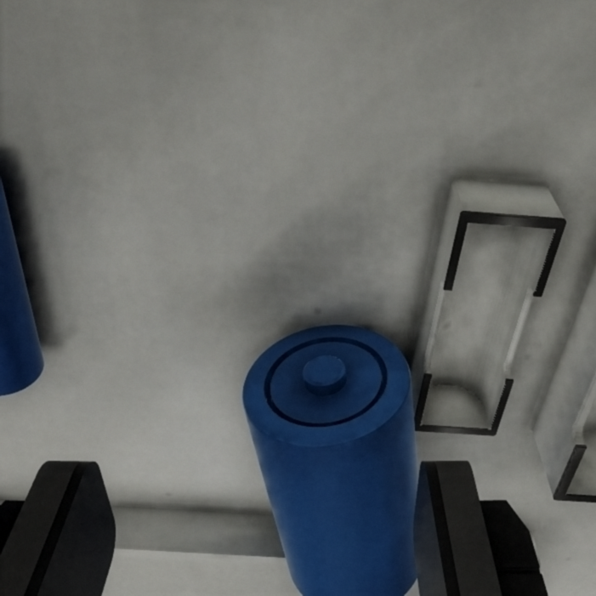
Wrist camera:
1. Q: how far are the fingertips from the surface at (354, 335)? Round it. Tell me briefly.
Around 5 cm, I'd say.
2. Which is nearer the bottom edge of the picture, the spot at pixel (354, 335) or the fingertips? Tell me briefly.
The fingertips are nearer the bottom of the picture than the spot at pixel (354, 335).
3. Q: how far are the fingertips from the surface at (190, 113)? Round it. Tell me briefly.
Around 7 cm, I'd say.
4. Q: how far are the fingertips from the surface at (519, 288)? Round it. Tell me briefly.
Around 7 cm, I'd say.
